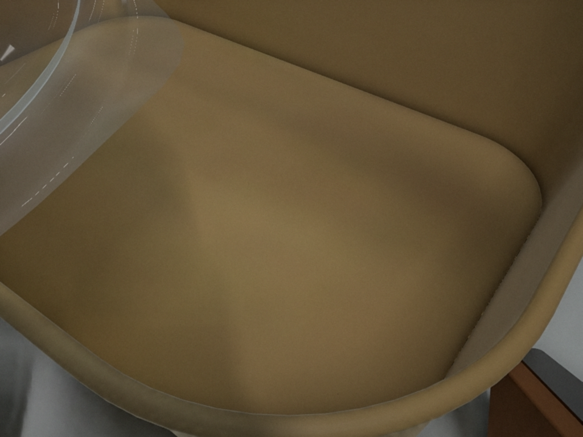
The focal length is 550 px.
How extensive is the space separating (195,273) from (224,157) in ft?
0.12

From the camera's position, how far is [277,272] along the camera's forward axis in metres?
0.10

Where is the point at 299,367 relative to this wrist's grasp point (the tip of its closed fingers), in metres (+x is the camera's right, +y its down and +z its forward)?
(0.008, -0.001, 0.013)

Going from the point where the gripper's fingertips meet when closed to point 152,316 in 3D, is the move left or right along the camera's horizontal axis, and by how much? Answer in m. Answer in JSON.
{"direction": "left", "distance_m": 0.018}

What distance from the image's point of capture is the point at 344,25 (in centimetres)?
14.6

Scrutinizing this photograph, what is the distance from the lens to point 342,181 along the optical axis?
0.12 meters

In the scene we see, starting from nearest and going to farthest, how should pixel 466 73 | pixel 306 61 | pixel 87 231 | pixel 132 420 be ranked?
pixel 132 420 < pixel 87 231 < pixel 466 73 < pixel 306 61

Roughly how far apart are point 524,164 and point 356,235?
0.156ft

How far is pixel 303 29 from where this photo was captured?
154mm

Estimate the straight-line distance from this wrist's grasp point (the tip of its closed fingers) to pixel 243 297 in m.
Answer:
0.03

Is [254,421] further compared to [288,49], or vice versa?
[288,49]

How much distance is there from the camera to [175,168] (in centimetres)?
12.5

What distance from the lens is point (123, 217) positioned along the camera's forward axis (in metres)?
0.11

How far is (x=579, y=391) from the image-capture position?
0.06 m

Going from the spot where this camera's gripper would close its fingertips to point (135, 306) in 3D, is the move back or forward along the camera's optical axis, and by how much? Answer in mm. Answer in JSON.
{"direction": "forward", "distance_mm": 21}

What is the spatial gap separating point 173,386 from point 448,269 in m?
0.06

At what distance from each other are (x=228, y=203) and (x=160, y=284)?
0.02 metres

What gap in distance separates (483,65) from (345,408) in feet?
0.29

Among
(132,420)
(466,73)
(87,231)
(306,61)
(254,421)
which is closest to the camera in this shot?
(254,421)

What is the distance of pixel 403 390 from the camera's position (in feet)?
0.29

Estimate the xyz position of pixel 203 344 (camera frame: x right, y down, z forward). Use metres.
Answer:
(-0.015, 0.021, 0.093)

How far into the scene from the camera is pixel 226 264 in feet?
0.34

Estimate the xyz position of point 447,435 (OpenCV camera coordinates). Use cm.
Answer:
(2.5, 3.4, 8.6)

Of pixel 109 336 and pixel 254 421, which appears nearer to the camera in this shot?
pixel 254 421

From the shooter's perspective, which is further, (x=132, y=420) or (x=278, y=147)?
(x=278, y=147)

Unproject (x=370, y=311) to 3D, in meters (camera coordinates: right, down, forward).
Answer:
(0.014, 0.017, 0.098)

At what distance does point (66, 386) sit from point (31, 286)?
0.02m
